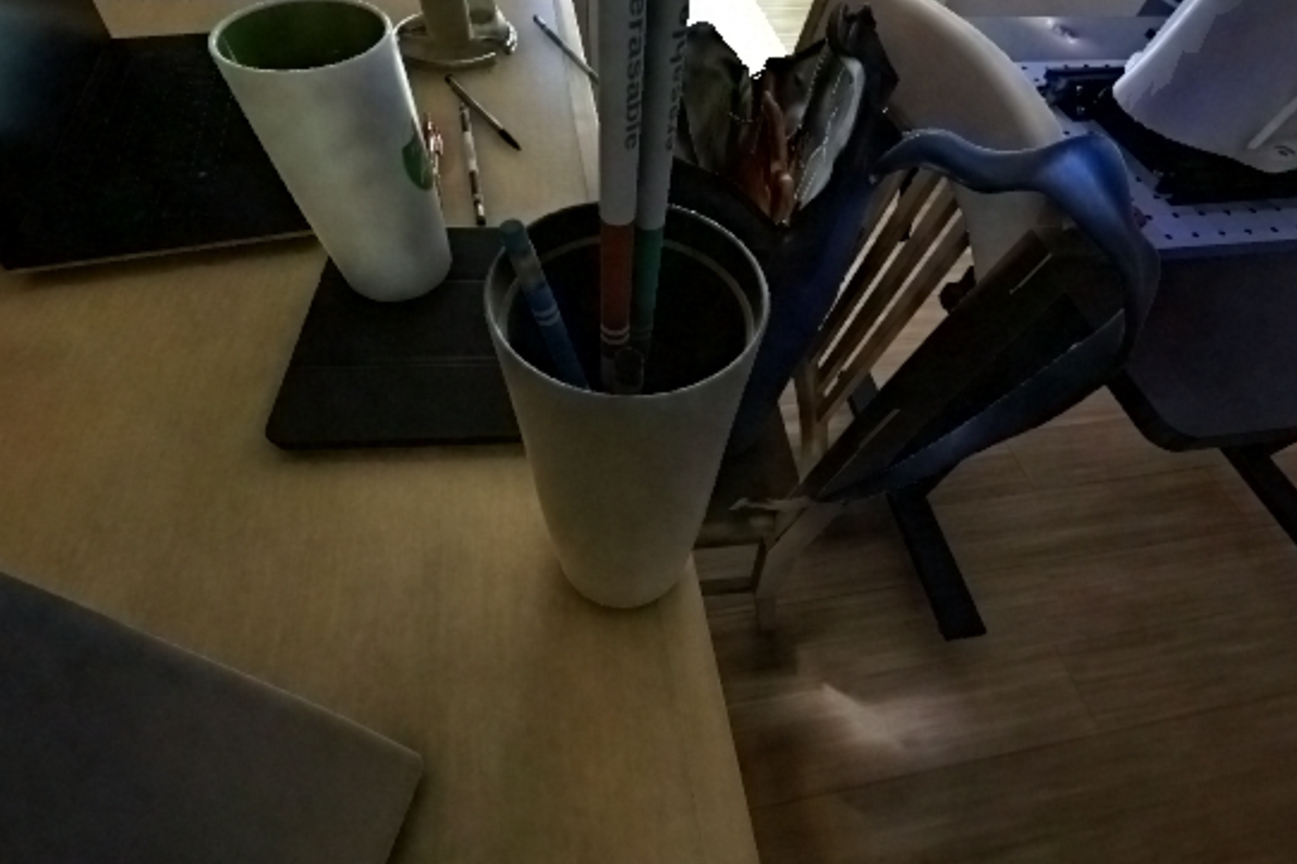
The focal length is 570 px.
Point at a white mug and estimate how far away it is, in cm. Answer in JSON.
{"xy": [336, 125], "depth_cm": 28.4}
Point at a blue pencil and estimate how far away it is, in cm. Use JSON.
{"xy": [518, 257], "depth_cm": 15.6}
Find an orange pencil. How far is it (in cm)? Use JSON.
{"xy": [618, 125], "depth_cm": 10.4}
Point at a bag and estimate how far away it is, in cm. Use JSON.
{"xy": [757, 171], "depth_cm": 56.7}
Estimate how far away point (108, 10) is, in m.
0.625
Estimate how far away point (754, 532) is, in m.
0.654
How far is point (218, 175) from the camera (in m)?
0.453
